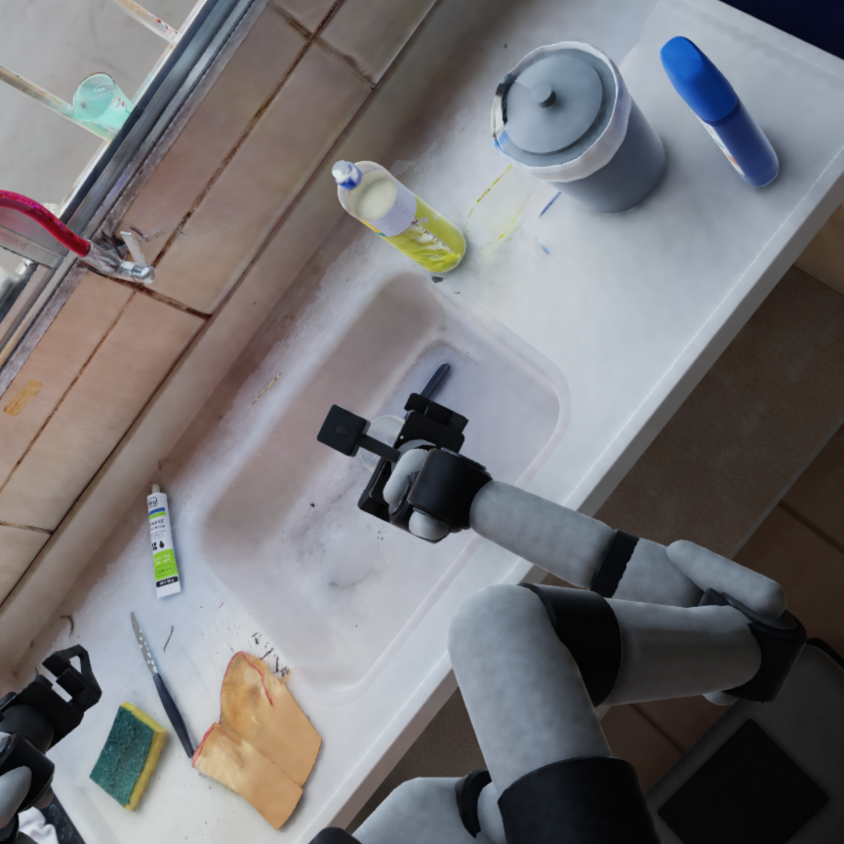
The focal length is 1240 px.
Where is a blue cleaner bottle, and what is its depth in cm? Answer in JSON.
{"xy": [718, 111], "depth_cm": 112.9}
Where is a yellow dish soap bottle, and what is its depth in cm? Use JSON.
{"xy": [383, 208], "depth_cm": 131.1}
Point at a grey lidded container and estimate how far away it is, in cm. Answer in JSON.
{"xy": [624, 179], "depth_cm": 128.5}
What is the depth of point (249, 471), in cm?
155.8
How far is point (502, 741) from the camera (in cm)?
82.0
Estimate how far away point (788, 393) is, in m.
1.801
